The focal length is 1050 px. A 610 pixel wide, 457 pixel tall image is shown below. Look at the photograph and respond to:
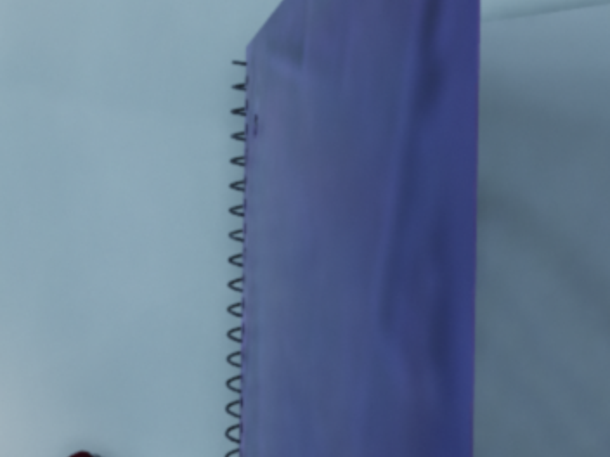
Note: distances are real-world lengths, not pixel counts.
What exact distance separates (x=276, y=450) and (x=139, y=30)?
0.181 metres

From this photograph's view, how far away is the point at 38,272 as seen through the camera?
1.361 feet

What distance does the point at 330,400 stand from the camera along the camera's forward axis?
0.210 metres

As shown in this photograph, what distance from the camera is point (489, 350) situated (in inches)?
11.08

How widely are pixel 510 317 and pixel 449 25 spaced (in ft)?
0.480

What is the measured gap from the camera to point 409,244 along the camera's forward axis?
0.160m

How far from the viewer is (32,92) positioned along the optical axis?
0.421 meters

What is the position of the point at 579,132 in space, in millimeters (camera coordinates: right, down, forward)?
(68, -24, 268)

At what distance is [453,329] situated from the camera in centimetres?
14.1

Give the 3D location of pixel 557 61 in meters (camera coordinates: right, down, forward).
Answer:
(0.064, -0.042, 0.272)

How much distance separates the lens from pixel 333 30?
21.4 cm

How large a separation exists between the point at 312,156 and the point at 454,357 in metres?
0.098

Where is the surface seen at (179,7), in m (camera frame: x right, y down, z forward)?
(-0.045, -0.078, 0.369)

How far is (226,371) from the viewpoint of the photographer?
1.152 ft

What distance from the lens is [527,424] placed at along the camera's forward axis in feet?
0.899

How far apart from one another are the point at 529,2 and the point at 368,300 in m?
0.137
